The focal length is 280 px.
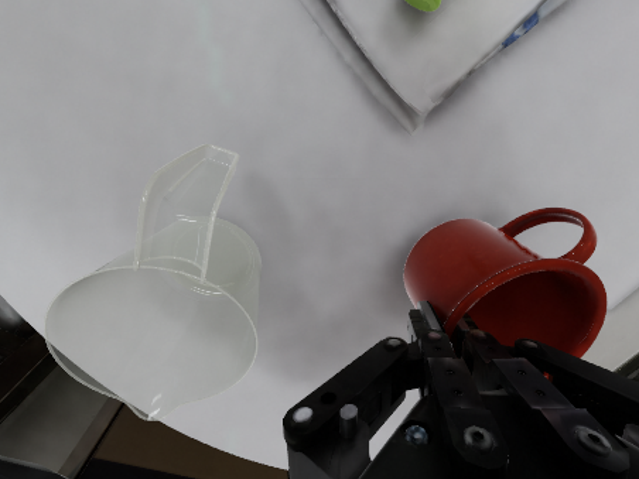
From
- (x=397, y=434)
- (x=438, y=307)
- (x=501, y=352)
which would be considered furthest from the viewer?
(x=438, y=307)

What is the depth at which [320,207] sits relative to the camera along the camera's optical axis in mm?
200

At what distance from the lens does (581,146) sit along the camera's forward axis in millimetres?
185

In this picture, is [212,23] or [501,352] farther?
[212,23]

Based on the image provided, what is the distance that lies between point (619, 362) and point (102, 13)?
47.0 cm

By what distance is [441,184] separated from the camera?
19.5 centimetres

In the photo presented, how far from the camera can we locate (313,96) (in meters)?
0.173

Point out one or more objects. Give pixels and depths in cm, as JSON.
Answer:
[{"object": "red mug", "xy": [498, 291], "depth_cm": 19.0}, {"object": "clear measuring cup", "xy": [139, 339], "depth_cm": 17.3}]

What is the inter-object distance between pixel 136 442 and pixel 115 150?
0.695m

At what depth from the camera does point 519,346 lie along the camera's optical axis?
9.6 cm

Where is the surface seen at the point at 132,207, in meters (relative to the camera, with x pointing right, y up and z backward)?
(-0.111, 0.018, -0.198)

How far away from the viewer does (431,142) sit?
7.22 inches

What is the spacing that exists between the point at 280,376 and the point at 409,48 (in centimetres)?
27.3

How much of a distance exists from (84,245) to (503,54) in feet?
0.956

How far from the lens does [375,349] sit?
10.4 cm

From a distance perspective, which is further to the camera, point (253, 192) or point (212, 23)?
point (253, 192)

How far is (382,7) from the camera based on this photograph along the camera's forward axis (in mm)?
142

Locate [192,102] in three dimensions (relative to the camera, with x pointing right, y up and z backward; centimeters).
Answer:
(-6.6, 7.5, -17.5)
